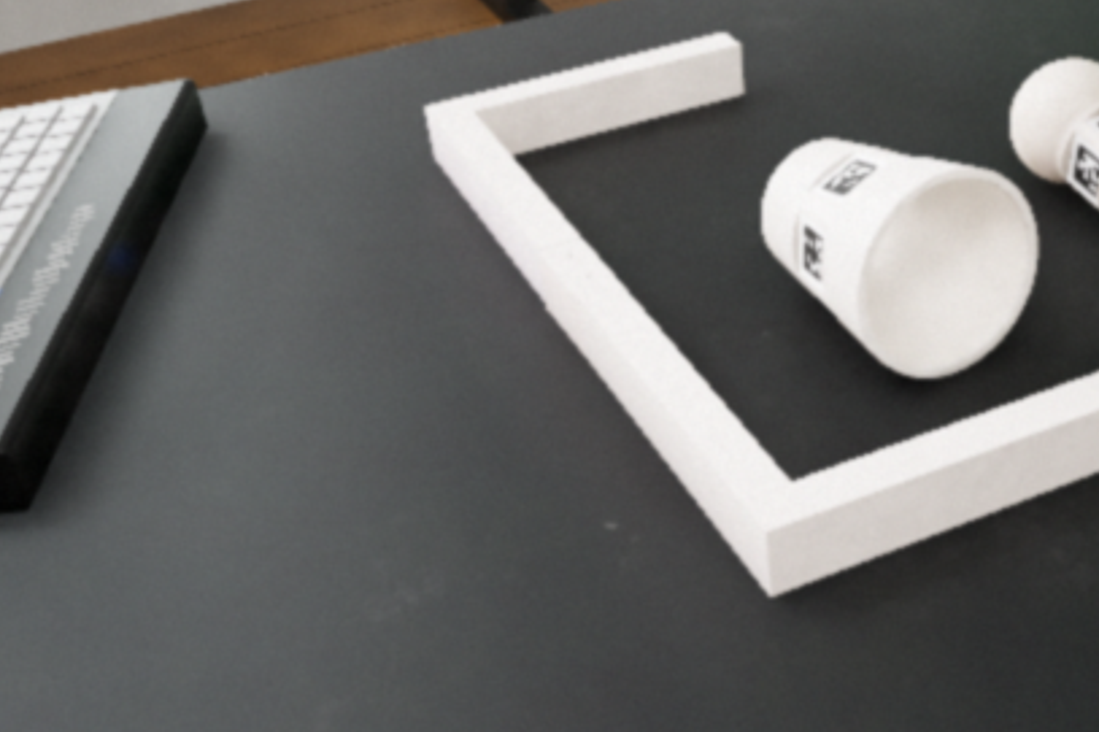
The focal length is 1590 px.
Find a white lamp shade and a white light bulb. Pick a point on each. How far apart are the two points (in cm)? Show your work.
White lamp shade: pixel (930, 301), depth ≈ 67.4 cm
White light bulb: pixel (1067, 114), depth ≈ 72.7 cm
Difference in the image plane ≈ 11.3 cm
Depth difference = 72.7 − 67.4 = 5.3 cm
Straight-line distance = √(difference in the image plane² + depth difference²) = √(11.3² + 5.3²) = 12.5 cm
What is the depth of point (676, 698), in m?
0.508
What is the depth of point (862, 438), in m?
0.613
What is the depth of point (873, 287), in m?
0.690
